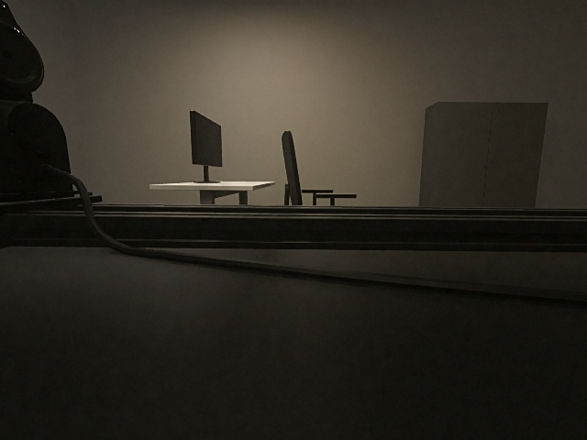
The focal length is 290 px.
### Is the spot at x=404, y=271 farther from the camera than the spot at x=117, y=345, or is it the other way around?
the spot at x=404, y=271

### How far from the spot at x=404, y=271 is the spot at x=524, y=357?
approximately 0.084 m

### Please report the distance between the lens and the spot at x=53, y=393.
approximately 0.078 m

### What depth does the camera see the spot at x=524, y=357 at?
approximately 0.089 m

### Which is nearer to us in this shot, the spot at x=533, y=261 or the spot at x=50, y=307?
the spot at x=50, y=307

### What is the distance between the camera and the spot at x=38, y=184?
approximately 0.277 m

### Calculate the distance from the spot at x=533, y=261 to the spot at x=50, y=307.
approximately 0.277 m

